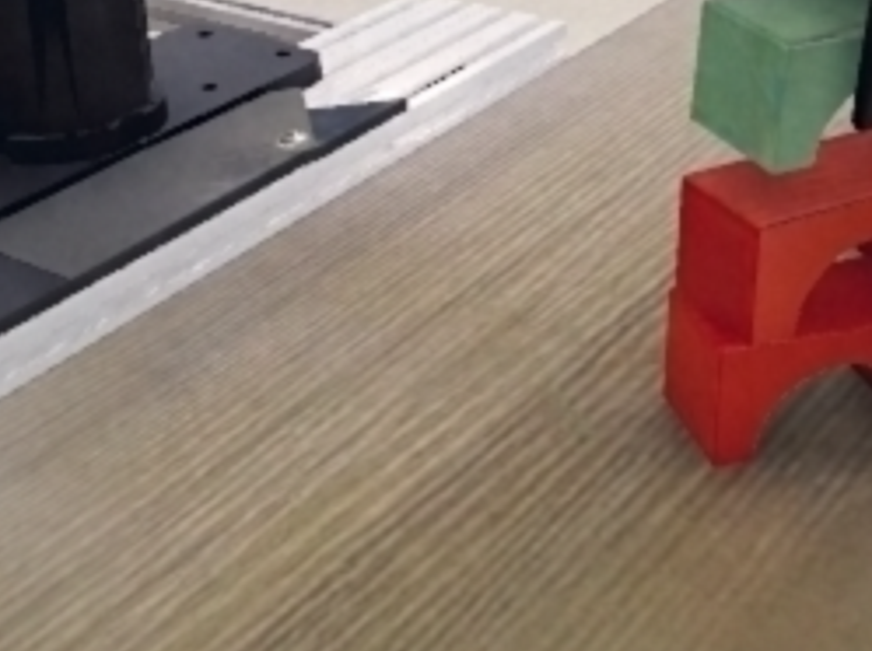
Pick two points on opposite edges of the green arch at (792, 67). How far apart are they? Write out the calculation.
True size ≈ 3.4 cm
Opposite edges: (697, 57), (857, 75)
Apparent size = sqrt((857 - 697)^2 + (75 - 57)^2) = 161 px
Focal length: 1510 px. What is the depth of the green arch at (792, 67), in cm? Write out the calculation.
Depth = focal length * true size / apparent size = 1510 * 3.4 / 161 = 31.9 cm
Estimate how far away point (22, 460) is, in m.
0.34
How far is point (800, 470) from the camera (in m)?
0.33
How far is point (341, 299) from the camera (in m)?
0.40
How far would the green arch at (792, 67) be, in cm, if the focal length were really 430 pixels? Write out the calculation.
Depth = focal length * true size / apparent size = 430 * 3.4 / 161 = 9.1 cm
